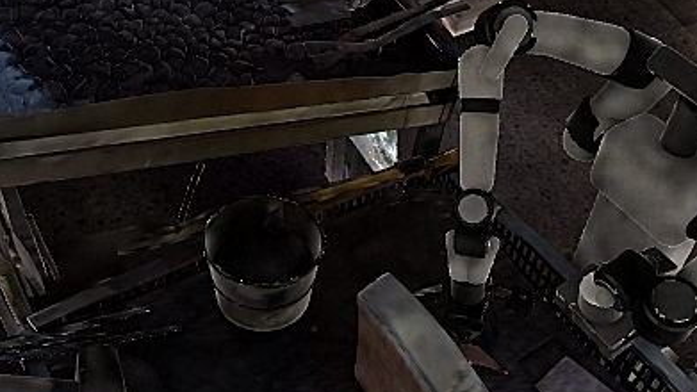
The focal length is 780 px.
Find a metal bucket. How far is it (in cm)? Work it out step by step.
Pixel: (252, 271)
Edge pixels: (262, 196), (262, 330)
Size in the image = 330 − 196 = 134 px
Actual size ≈ 23.6 cm
Depth = focal length × actual size ÷ size in the image = 780 × 23.6 ÷ 134 = 137.4 cm
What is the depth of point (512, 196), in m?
2.367
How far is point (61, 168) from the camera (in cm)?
124.4
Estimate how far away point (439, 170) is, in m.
1.456
